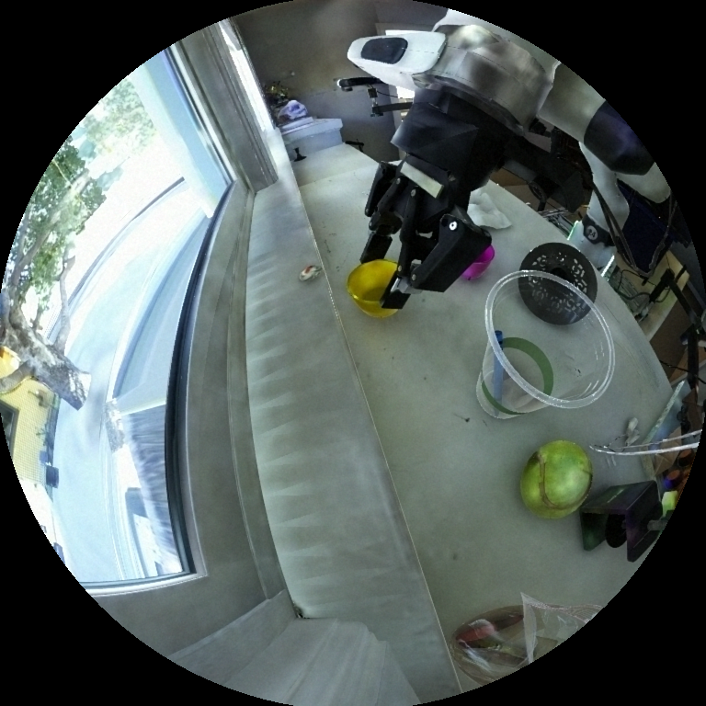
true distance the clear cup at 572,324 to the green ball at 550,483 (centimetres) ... 11.2
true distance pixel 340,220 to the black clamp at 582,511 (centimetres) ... 51.3
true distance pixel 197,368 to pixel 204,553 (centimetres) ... 10.1
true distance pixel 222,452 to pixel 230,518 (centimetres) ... 3.8
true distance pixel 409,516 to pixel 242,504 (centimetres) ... 13.3
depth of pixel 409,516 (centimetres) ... 17.0
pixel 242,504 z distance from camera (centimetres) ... 11.3
